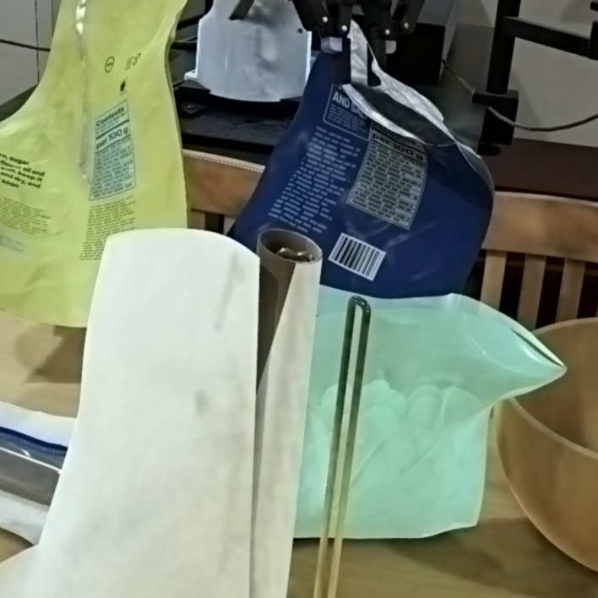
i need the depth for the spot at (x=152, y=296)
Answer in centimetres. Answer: 70.7 cm
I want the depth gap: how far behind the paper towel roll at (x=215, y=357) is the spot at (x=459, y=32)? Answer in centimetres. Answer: 158.7 cm
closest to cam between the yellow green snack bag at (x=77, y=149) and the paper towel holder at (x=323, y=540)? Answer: the paper towel holder
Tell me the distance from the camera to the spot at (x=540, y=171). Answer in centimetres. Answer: 289.3 cm
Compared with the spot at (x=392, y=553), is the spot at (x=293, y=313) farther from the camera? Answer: nope
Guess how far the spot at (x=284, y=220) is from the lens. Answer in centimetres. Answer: 107.3 cm
